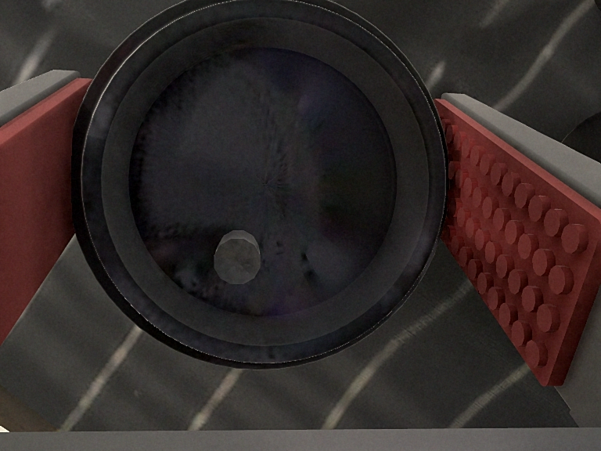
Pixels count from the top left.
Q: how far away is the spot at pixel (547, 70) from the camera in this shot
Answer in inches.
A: 8.3 in
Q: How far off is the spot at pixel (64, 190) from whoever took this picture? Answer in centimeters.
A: 8.1 cm
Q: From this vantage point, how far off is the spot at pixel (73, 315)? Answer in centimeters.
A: 20.1 cm
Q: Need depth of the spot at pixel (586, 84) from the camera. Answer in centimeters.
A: 21.3 cm
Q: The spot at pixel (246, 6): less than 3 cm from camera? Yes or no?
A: No
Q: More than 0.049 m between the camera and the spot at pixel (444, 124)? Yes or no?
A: Yes
